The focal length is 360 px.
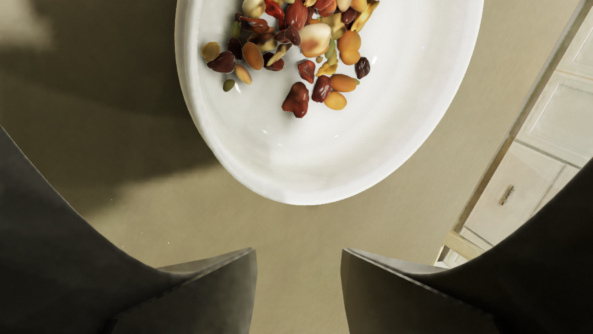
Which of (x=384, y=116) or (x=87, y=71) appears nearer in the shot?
(x=87, y=71)

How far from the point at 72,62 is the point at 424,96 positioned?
194mm

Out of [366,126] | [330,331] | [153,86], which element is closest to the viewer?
[153,86]

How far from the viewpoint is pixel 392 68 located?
0.784 ft

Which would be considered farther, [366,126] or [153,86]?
[366,126]

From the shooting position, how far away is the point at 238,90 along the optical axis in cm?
20.3

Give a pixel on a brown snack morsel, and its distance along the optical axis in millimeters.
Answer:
(216,60), 178 millimeters

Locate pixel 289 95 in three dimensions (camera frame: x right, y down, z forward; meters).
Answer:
(-0.004, -0.044, 0.225)

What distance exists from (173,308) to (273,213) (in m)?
0.24

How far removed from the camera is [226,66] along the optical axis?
183 millimetres

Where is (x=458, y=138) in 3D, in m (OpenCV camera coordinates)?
(0.164, -0.029, 0.370)

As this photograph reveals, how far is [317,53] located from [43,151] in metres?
0.15

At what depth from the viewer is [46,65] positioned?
0.551 feet

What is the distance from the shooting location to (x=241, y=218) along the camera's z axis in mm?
273

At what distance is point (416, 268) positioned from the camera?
0.07 m

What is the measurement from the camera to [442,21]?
0.701ft

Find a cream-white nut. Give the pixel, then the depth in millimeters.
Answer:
(312,42), 205 millimeters

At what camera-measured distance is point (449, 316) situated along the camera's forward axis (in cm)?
4.3

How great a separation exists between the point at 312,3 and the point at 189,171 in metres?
0.12
